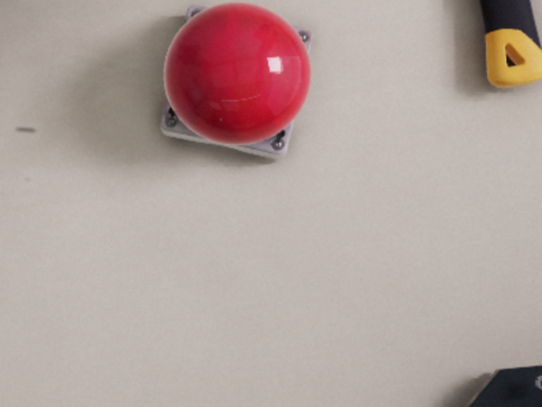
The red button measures 8.9 centimeters across.
